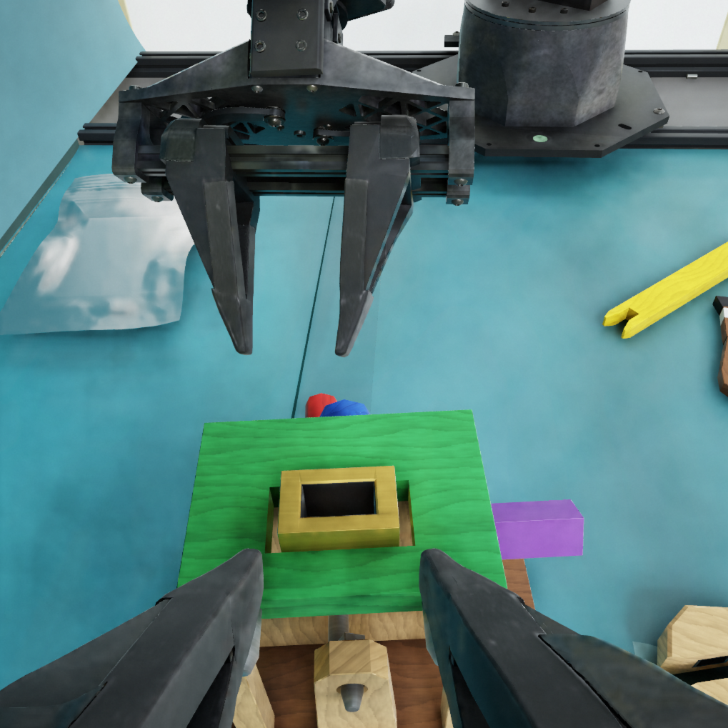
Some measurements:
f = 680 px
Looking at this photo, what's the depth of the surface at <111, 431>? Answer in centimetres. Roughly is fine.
roughly 36 centimetres
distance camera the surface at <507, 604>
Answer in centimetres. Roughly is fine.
roughly 11 centimetres
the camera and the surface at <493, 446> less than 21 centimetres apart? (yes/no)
no
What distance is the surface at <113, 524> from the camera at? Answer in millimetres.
roughly 321 millimetres
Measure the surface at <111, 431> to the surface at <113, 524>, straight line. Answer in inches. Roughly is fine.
roughly 2 inches
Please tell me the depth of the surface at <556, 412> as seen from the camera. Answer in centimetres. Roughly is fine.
roughly 36 centimetres
